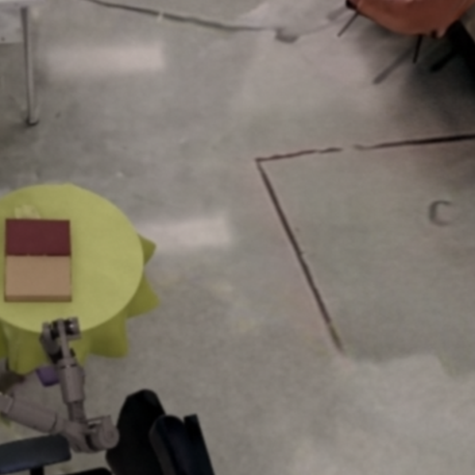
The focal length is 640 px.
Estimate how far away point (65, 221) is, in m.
2.259
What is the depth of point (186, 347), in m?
2.956
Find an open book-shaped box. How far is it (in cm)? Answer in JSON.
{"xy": [31, 280], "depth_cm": 212.4}
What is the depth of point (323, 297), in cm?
321.3
